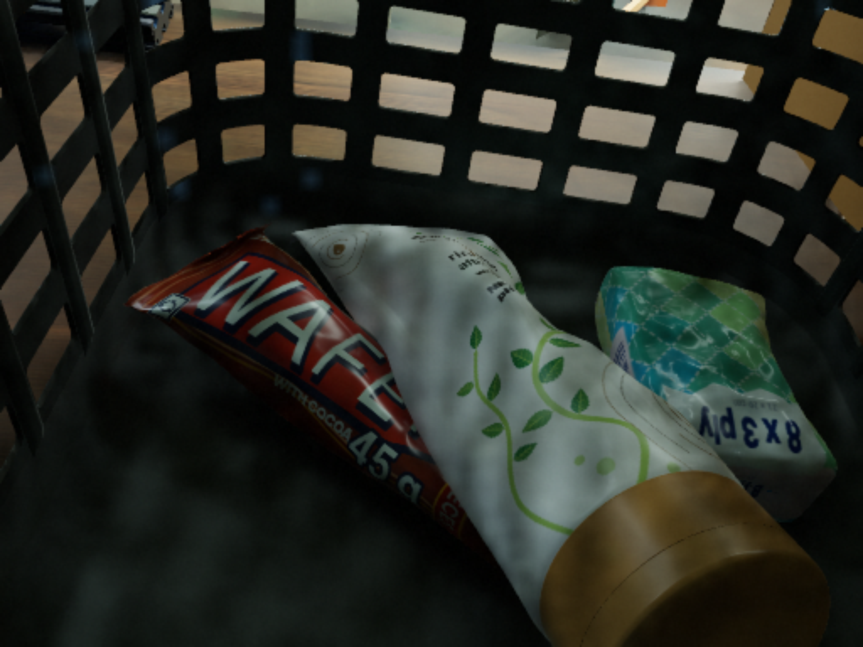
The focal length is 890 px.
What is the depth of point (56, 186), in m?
0.21
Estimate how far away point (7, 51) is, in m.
0.19
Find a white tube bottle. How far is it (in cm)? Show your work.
Location: (573, 438)
Edges: (468, 516), (627, 374)
Size in the image = sqrt((627 - 468)^2 + (516 - 374)^2) = 213 px
Real size: about 4.5 cm
Distance from the camera = focal length * real size / size in the image = 890 * 4.5 / 213 = 18.8 cm
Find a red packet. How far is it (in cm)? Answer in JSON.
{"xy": [317, 383], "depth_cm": 22.3}
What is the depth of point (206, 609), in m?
0.20
